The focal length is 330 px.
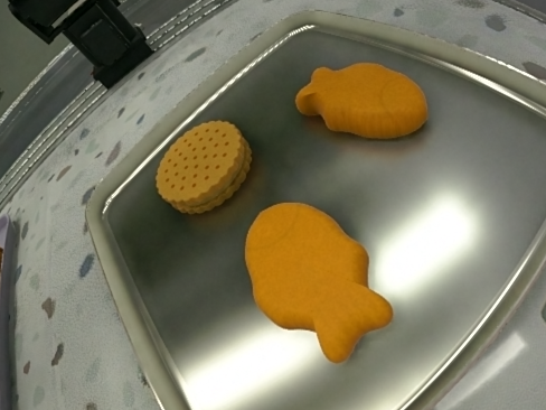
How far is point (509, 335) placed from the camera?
2.92 inches

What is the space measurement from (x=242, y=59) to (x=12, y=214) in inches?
10.50

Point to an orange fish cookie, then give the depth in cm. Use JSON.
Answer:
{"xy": [331, 298], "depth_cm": 8.7}

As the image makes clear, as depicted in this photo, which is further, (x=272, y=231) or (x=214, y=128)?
(x=214, y=128)

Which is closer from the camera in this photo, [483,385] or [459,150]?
[483,385]

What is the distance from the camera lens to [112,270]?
0.14 metres

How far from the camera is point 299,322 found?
91mm

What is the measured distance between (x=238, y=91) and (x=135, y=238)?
9.9 centimetres

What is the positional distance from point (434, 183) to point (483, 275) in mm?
36

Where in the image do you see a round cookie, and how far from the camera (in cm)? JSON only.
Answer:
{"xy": [206, 169], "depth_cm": 13.8}

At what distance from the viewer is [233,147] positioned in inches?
5.46

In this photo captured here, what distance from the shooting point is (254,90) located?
0.18m

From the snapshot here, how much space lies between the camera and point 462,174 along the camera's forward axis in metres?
0.10

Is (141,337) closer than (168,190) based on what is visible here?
Yes

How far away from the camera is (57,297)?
16.0cm

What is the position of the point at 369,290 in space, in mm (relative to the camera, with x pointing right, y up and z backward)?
(26, -23, -85)

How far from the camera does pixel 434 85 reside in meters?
0.13

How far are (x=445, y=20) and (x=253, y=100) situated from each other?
12.2 centimetres

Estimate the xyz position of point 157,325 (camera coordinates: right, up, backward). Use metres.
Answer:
(-0.046, -0.048, -0.121)
